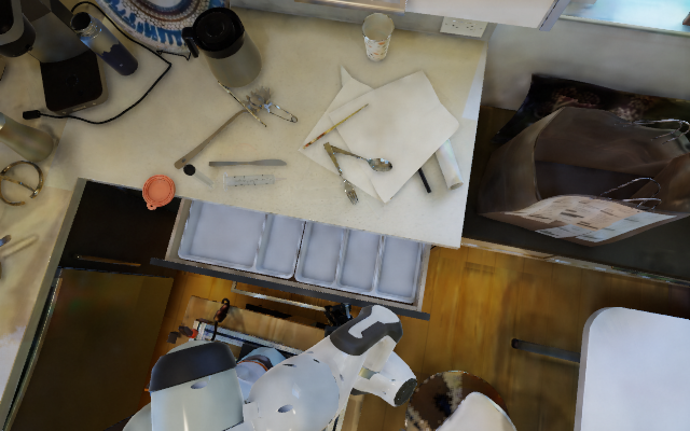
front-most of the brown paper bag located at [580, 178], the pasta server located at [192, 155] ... pasta server
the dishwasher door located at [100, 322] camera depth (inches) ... 53.5
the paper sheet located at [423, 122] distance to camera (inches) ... 41.2
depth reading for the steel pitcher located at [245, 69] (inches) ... 42.9
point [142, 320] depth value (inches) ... 64.2
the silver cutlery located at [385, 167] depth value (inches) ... 42.2
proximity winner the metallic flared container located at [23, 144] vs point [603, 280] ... metallic flared container located at [23, 144]
